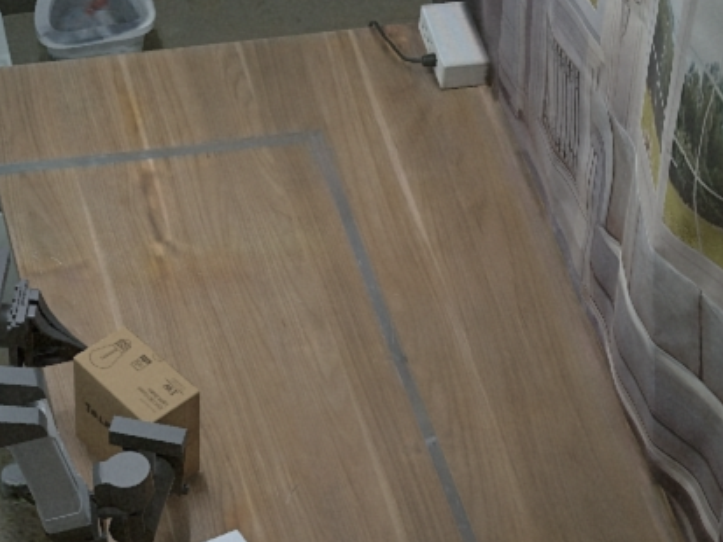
Give me the range from the camera to the white power socket box located at <445, 28>. Answer in a sentence. The depth is 505 cm.
How much larger is the depth of the spot at <100, 191> than that of the spot at <119, 464>? Tell me briefly. Estimated 70 cm.
Please compute the straight-line distance between the white power socket box located at <445, 28> and the spot at <592, 422>. Tell me briefly. Around 75 cm, point to point.
What's the range from the camera to the spot at <503, 30>? Answer in a sentence. That's 492 cm.
What depth does the camera see the spot at <592, 422> at? Answer in a sentence. It's roughly 457 cm from the lens.
Tell me how far it is between the spot at <456, 56> and the spot at <228, 123>. Answer in a sentence. They're about 35 cm apart.
how far away is the spot at <100, 191> from the spot at <119, 464>
Tell me briefly. Looks like 78 cm.
